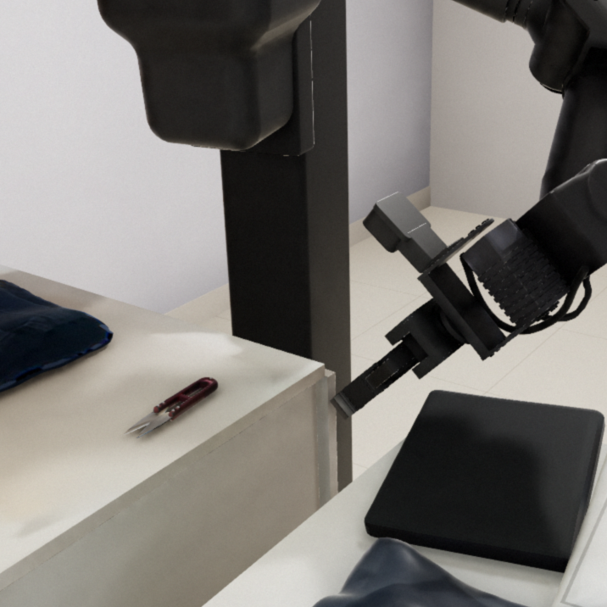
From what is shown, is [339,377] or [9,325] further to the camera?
[339,377]

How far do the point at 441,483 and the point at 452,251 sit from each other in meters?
0.208

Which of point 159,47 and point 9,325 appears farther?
point 159,47

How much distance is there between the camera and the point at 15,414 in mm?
917

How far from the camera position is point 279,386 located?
3.128 ft

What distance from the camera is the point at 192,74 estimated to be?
125.9cm

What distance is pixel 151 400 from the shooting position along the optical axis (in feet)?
3.066

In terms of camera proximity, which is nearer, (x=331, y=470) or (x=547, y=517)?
(x=547, y=517)

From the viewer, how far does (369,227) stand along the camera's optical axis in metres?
0.911

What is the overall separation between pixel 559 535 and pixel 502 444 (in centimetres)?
14.6

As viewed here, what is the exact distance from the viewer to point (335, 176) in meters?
1.558

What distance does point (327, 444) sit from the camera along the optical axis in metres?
1.042

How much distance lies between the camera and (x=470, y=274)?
2.943ft

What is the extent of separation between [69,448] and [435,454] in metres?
0.335

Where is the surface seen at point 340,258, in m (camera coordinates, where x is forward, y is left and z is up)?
(1.627, -0.062, 0.075)

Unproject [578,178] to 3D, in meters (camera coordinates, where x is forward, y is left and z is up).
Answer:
(0.838, -0.239, 0.109)

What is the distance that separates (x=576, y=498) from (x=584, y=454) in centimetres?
7.2

